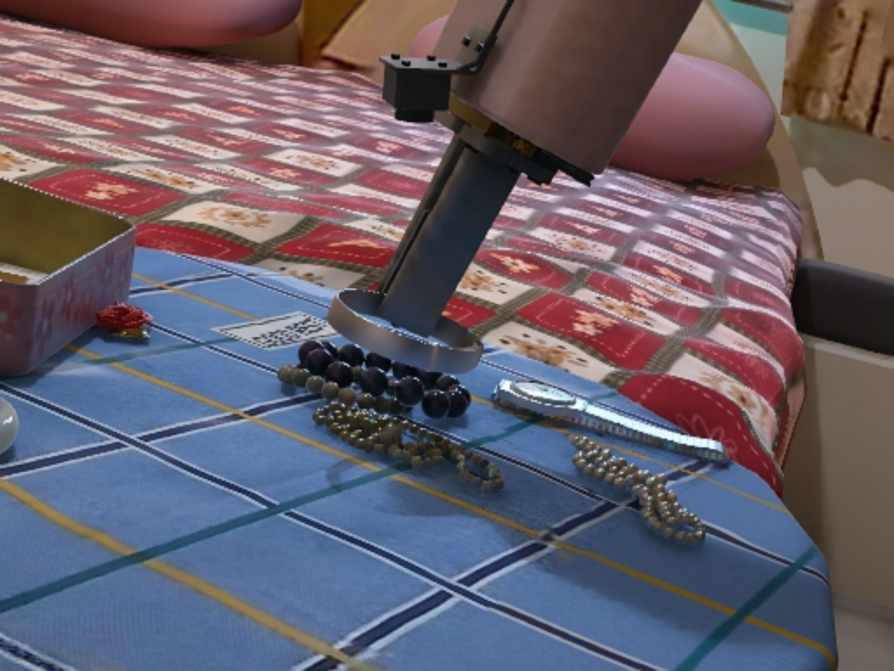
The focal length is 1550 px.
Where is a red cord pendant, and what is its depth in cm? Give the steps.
Pixel: (116, 324)
Opposite edges: (96, 313), (141, 326)
Span in the image = √((141 - 96)² + (326 - 313)²) = 47 px
Real span ≈ 2.3 cm
Depth = focal length · real span / span in the image = 1550 · 2.3 / 47 = 75.9 cm
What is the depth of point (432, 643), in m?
0.498
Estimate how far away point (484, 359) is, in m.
0.924
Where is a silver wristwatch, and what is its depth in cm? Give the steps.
Pixel: (540, 404)
Opposite edges: (496, 388), (727, 450)
Span in the image = √((727 - 496)² + (450 - 388)²) = 239 px
Real span ≈ 12.4 cm
Depth = focal length · real span / span in the image = 1550 · 12.4 / 239 = 80.4 cm
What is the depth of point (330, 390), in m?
0.731
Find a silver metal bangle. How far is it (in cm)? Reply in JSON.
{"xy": [364, 336], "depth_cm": 62.3}
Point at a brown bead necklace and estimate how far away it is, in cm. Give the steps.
Pixel: (381, 430)
Opposite edges: (313, 412), (500, 474)
Span in the image = √((500 - 313)² + (474 - 412)²) = 197 px
Real span ≈ 9.1 cm
Depth = focal length · real span / span in the image = 1550 · 9.1 / 197 = 71.6 cm
